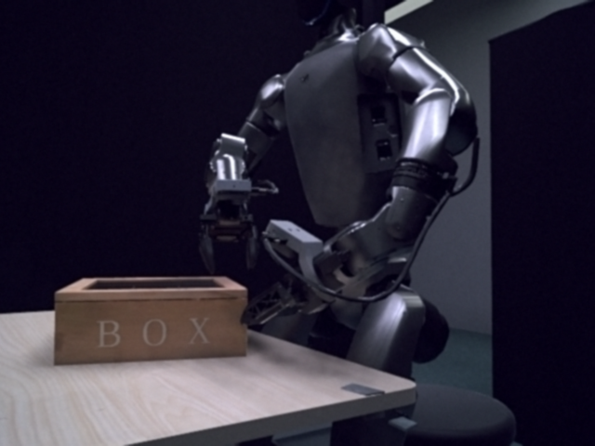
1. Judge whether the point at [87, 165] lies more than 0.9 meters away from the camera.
yes
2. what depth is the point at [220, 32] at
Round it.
2.2 meters
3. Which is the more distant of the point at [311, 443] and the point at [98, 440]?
the point at [311, 443]
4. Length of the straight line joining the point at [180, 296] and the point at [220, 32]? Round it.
1.9 meters
